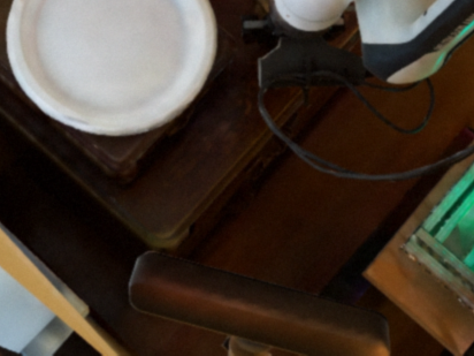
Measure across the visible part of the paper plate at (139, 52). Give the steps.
True span ~ 26.2 cm
Opposite edges: (6, 38), (217, 38)
Span in the image = 217 - 6 = 211 px
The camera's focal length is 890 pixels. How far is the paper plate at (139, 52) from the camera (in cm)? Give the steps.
Depth = focal length * true span / span in the image = 890 * 26.2 / 211 = 110.5 cm
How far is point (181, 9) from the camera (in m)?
1.161
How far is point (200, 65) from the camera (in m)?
1.126
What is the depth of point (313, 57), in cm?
110.5
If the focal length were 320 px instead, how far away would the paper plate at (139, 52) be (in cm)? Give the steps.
Depth = focal length * true span / span in the image = 320 * 26.2 / 211 = 39.7 cm
